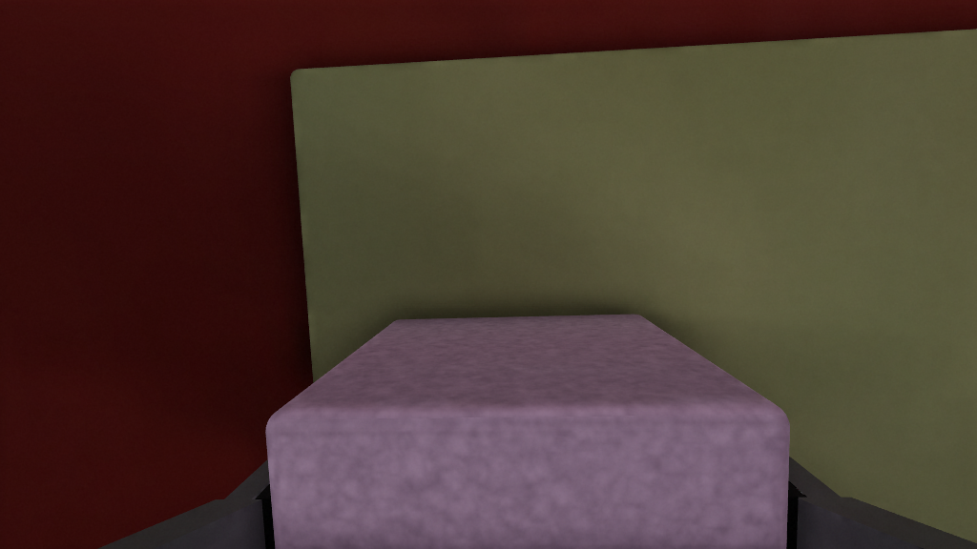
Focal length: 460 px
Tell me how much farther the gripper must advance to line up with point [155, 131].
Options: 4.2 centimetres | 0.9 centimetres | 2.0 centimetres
4.2 centimetres
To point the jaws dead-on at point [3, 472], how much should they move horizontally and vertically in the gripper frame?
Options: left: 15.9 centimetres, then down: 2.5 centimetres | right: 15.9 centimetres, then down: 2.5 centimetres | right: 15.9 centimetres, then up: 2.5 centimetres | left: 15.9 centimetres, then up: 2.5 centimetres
left: 15.9 centimetres, then down: 2.5 centimetres
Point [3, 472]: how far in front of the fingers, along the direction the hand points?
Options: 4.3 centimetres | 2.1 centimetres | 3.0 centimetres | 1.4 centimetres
4.3 centimetres
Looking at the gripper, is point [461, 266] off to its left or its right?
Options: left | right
left
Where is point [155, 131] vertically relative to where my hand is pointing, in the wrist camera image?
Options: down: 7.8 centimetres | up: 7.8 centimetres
up: 7.8 centimetres
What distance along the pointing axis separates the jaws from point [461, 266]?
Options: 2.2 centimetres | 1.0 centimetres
2.2 centimetres
